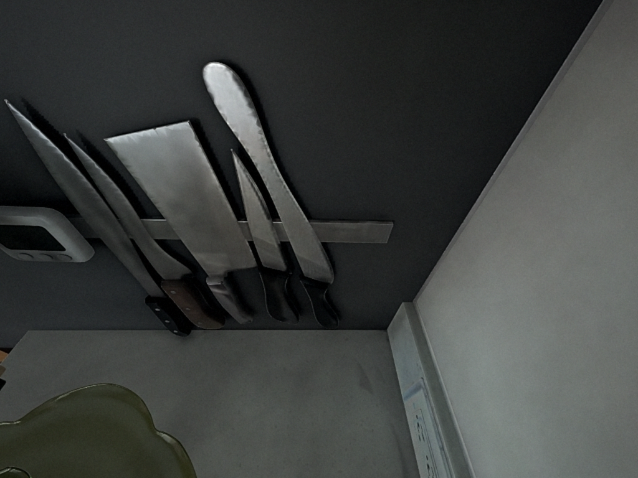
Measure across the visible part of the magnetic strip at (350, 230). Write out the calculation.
Actual span: about 8.2 cm
Edges: (314, 230), (390, 232)
Span in the image = sqrt((390 - 314)^2 + (232 - 230)^2) = 76 px
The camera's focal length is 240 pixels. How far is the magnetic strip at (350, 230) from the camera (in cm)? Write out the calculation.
Distance = focal length * actual span / span in the image = 240 * 8.2 / 76 = 25.9 cm
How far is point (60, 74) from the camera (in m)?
0.158
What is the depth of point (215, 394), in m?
0.363
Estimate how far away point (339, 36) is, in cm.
14.7
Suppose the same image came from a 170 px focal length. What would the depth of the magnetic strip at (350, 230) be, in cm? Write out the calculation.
Distance = focal length * actual span / span in the image = 170 * 8.2 / 76 = 18.3 cm
